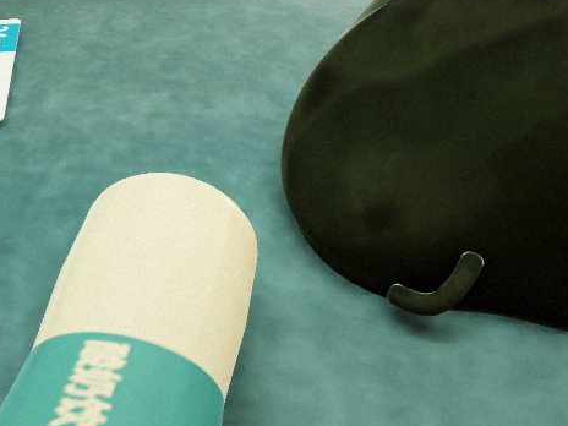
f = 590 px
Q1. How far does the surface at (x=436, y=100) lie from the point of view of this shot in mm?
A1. 234mm

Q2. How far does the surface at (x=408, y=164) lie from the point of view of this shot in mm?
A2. 234mm

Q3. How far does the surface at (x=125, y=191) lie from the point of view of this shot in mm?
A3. 198mm

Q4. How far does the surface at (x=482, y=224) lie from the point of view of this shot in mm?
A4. 225mm

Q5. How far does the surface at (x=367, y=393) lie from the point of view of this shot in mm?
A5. 219mm

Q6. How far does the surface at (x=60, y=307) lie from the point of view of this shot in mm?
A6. 169mm

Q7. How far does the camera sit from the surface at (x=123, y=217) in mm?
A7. 188mm

